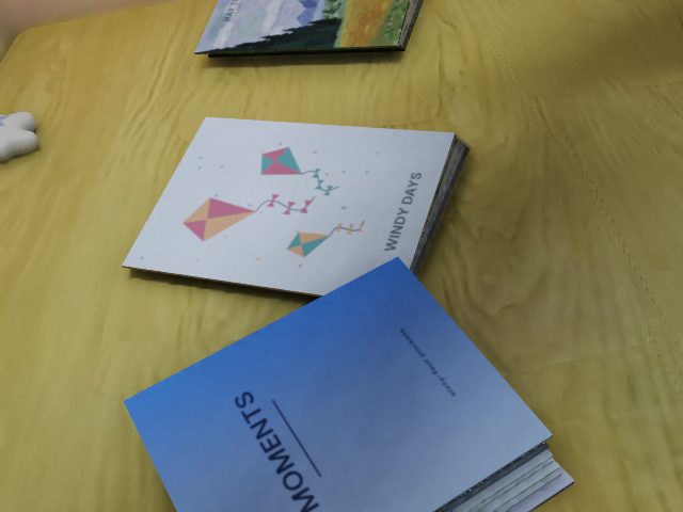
Looking at the point at (651,196) and the point at (668,386), the one further back is the point at (651,196).
Along the camera's viewing axis, the point at (70,260) is 52.6 cm out.
Seen from the camera, the point at (625,353) lies at a depth of 39.7 cm.
